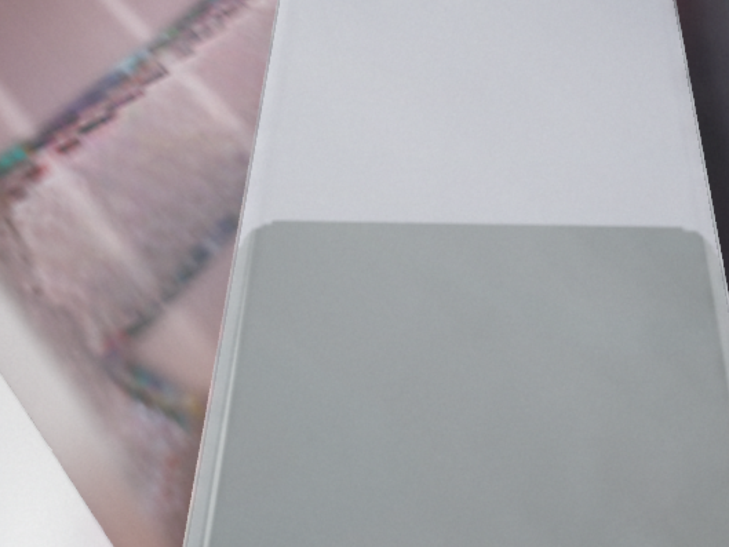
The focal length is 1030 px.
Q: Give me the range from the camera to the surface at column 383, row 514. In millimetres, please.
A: Roughly 88 mm from the viewpoint.
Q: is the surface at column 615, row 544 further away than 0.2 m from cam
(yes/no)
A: no
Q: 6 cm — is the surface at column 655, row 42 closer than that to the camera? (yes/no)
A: no
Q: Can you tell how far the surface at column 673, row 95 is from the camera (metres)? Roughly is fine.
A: That's 0.12 m.
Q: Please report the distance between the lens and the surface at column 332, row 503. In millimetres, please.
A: It's roughly 89 mm from the lens.
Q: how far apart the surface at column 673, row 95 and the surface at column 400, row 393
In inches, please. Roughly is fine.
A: About 2 in.
